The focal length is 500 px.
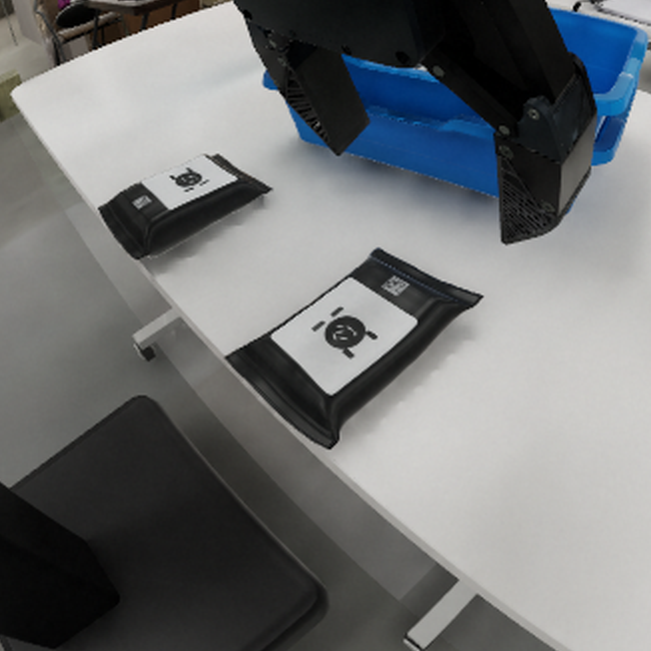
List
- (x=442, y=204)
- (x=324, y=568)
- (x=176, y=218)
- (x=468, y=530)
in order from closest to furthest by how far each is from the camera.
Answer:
(x=468, y=530) → (x=176, y=218) → (x=442, y=204) → (x=324, y=568)

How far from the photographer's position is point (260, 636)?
2.213 feet

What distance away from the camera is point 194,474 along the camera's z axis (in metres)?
0.867

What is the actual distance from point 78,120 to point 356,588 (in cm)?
91.3

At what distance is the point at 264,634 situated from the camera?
0.677m

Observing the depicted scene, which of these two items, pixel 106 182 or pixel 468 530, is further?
pixel 106 182

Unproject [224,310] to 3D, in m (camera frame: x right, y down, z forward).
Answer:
(-0.068, -0.009, 0.335)

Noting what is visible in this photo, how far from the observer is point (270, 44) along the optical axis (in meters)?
0.184

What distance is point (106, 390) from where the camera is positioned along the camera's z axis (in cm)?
123.1

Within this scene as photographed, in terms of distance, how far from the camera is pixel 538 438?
0.810 ft

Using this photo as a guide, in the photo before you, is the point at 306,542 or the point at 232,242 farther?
the point at 306,542

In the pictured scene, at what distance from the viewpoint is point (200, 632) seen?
0.680m

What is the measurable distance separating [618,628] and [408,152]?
0.369 m

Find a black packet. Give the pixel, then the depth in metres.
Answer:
[390,330], 0.272 metres

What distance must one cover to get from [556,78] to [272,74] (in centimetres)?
14.3

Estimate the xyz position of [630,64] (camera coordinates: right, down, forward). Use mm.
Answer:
(249, -206, 314)

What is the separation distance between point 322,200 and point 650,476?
1.035 feet

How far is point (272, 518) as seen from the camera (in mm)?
981
